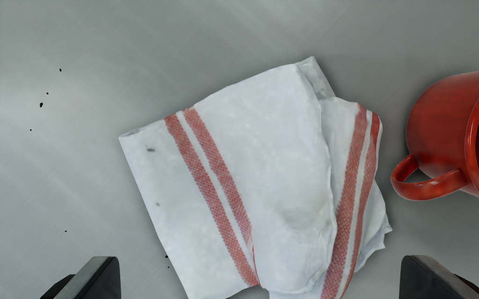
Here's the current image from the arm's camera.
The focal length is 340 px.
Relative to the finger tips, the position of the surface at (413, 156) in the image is higher.
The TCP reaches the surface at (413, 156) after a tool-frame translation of 11.6 cm to the right, 1.7 cm up and 12.7 cm forward.
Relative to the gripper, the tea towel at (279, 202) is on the right.
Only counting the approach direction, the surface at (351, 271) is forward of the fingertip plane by 8.7 cm.
